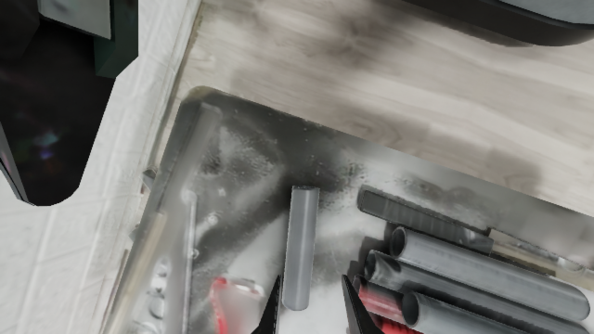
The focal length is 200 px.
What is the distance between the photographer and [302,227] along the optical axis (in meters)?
0.148

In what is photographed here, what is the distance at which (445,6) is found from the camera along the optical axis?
333 mm

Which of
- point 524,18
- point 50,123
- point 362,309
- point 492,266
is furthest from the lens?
point 524,18

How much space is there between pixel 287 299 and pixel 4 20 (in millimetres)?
174

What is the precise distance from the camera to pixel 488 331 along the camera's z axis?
0.123 m

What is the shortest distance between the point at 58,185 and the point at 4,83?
22mm

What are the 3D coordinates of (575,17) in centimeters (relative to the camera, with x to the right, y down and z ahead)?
(39.6, -21.3, 28.2)

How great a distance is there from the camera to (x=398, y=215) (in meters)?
0.155

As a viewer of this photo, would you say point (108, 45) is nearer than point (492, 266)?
Yes

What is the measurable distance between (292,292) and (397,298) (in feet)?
0.253

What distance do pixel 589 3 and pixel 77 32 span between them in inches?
20.41

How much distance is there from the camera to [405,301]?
14.3 cm

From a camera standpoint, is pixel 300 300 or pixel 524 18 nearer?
pixel 300 300

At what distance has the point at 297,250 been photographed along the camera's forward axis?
0.486ft

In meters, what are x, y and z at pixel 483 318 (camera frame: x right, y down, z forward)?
(0.121, 0.099, 0.130)

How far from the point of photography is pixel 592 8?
0.267 meters

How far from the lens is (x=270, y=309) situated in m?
0.087
